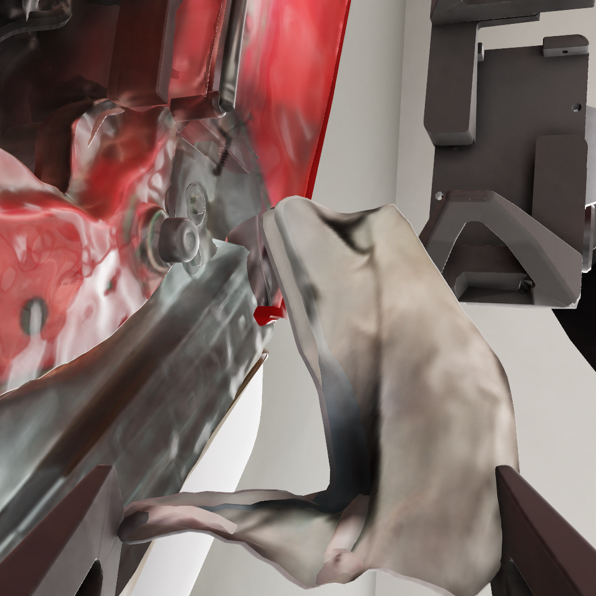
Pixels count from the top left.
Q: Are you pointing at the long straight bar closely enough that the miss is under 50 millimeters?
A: yes
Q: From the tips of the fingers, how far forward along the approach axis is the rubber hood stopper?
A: 197 millimeters
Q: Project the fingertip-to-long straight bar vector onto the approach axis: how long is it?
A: 290 millimeters
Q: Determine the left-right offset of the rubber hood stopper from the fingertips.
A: left 56 millimeters
